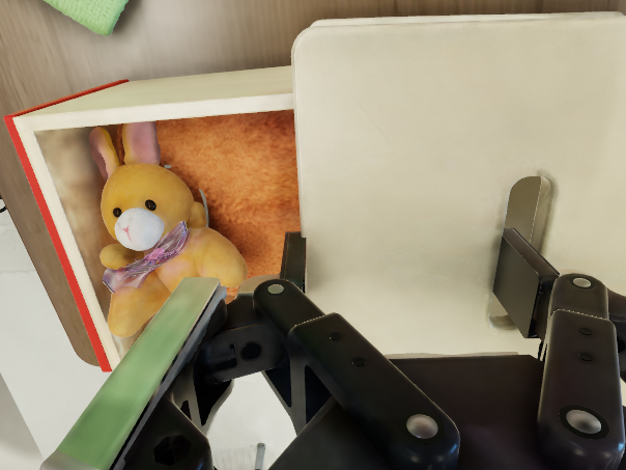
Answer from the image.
Question: What is the distance between the camera and the orange toy at (144, 267)? Measure in cm. A rough figure will do. Don't use digits.
Answer: Sixteen centimetres

Question: Which has the larger depth value, the spot at (265, 323) or the spot at (64, 101)?
Answer: The spot at (64, 101)

Question: how far away is the spot at (423, 376) from the camera in this shot
Measure in cm. A rough figure will do. Don't use digits.
Answer: Nine centimetres

